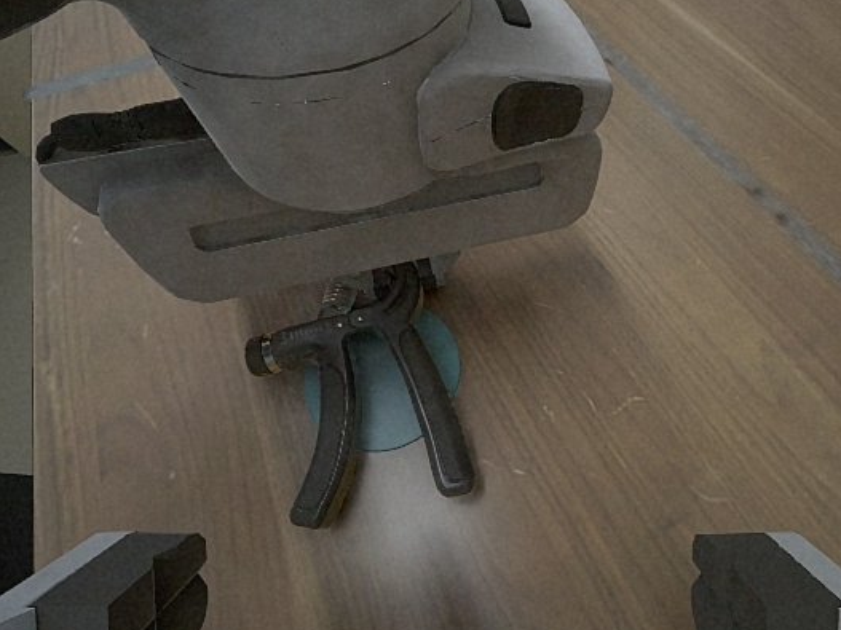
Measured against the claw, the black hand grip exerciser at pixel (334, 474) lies left.
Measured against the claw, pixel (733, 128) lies right.
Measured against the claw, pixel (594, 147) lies right.
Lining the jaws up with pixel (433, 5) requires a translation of 0.6 cm left and 11.0 cm up.
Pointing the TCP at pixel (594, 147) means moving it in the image up.
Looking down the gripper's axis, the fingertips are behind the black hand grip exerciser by 12.1 cm.
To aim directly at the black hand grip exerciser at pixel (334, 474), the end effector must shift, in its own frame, down.
